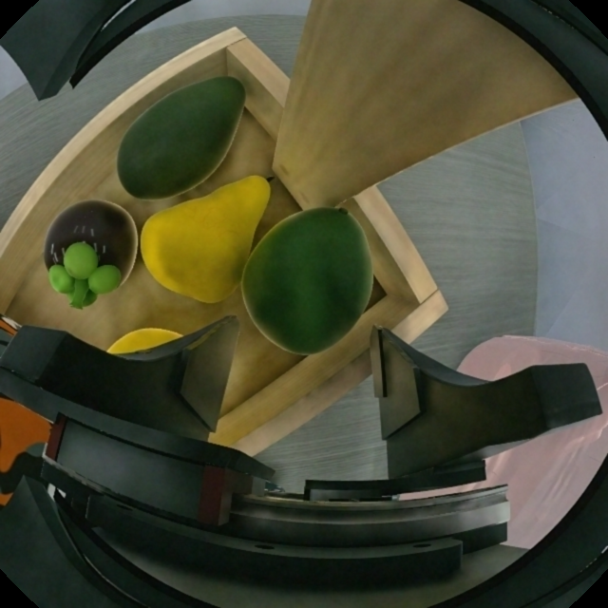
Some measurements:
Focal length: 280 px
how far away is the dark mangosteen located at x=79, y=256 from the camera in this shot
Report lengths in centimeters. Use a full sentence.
In camera coordinates, the dark mangosteen located at x=79, y=256 has a depth of 11.1 cm.

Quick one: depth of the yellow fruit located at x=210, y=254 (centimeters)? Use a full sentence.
The yellow fruit located at x=210, y=254 is at a depth of 13.0 cm.

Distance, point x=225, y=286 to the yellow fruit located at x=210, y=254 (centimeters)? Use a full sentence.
As the crow flies, point x=225, y=286 to the yellow fruit located at x=210, y=254 is 2.1 cm.

